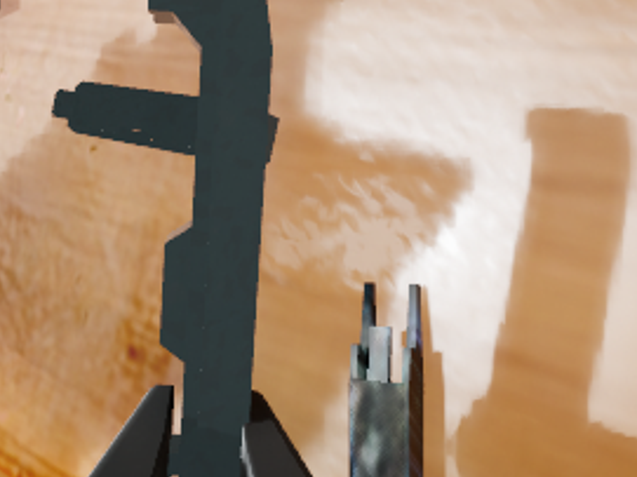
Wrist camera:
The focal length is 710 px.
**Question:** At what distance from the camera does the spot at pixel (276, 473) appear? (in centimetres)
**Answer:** 7.9

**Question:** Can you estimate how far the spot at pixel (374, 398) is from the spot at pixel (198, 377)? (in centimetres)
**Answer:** 6.6

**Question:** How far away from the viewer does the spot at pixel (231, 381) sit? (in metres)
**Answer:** 0.090

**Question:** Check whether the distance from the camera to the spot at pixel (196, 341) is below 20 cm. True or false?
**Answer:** True.

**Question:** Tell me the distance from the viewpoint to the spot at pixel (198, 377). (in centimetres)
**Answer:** 9.1

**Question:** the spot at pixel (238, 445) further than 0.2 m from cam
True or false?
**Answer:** False.

